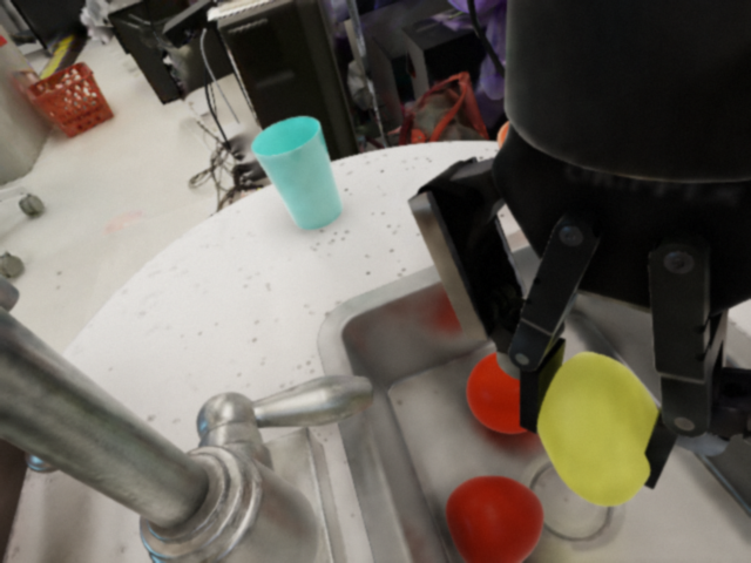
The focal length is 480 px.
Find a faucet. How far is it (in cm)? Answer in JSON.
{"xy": [136, 470], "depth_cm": 11.6}
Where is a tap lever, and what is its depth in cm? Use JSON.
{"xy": [339, 397], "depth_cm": 20.5}
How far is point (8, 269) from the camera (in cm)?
148.1
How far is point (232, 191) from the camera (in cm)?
151.7
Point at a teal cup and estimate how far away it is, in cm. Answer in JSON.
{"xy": [309, 203], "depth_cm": 32.6}
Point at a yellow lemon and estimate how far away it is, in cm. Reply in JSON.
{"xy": [588, 394], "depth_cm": 16.2}
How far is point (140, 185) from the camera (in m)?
1.74
